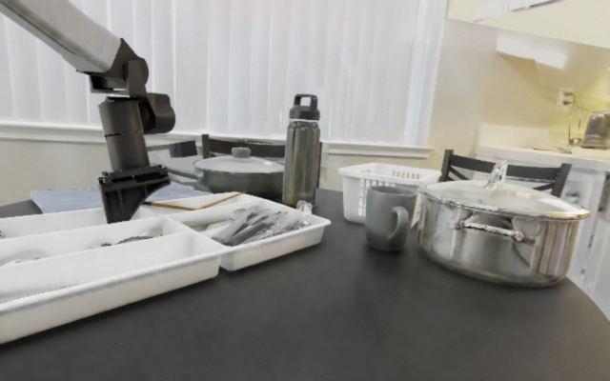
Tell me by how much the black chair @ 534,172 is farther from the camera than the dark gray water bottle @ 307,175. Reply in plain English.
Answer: From the viewpoint, the black chair @ 534,172 is farther than the dark gray water bottle @ 307,175 by approximately 450 mm.
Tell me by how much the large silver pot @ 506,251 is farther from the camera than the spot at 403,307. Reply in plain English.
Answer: From the viewpoint, the large silver pot @ 506,251 is farther than the spot at 403,307 by approximately 71 mm.
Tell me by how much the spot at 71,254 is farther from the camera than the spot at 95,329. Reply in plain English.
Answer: From the viewpoint, the spot at 71,254 is farther than the spot at 95,329 by approximately 63 mm.
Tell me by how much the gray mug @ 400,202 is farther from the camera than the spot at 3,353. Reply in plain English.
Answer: From the viewpoint, the gray mug @ 400,202 is farther than the spot at 3,353 by approximately 290 mm.
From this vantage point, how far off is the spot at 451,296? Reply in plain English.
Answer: The distance from the camera to the spot at 451,296 comes out to 472 mm.
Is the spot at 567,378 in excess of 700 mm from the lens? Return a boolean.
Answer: false
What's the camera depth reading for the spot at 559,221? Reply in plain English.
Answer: The z-distance from the camera to the spot at 559,221 is 497 mm.
